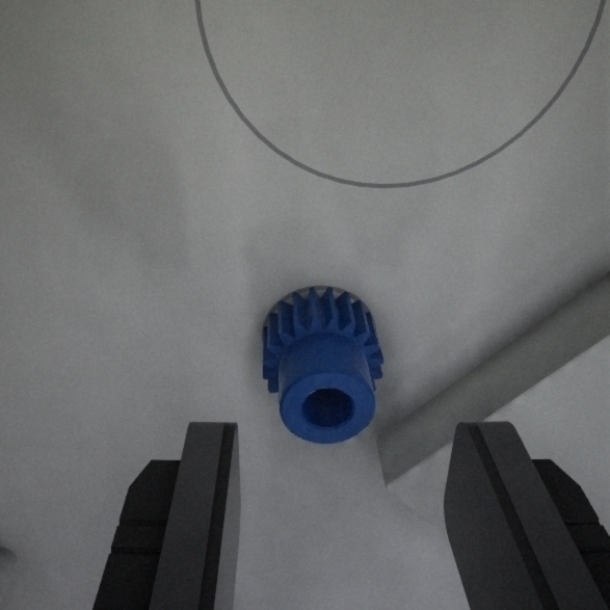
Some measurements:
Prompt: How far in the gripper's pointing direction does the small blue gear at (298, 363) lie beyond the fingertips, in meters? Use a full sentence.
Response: The gripper's remaining advance to be level with the small blue gear at (298, 363) is 0.020 m.

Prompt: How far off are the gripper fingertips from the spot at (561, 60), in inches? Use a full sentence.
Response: Measured from the fingertips, the spot at (561, 60) is 2.9 in away.

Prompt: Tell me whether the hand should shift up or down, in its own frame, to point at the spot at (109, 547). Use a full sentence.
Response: In the gripper's frame, the vertical direction toward the spot at (109, 547) is down.

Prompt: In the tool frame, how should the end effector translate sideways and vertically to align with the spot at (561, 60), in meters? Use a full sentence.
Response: In the gripper's frame, pointing the fingers straight at the spot at (561, 60) calls for a shift of 0.035 m to the right and 0.054 m up.

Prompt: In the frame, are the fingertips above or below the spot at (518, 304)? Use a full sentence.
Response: The fingertips appear below the spot at (518, 304) in the frame.

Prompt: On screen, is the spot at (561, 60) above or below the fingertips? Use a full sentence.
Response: The spot at (561, 60) appears above the fingertips in the 2D image.

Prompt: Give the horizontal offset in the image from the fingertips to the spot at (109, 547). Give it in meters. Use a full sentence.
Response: For the fingers to line up with the spot at (109, 547), the hand should shift 0.051 m to the left.

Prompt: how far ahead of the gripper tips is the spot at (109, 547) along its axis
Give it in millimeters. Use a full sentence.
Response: The gripper's remaining advance to be level with the spot at (109, 547) is 39 mm.

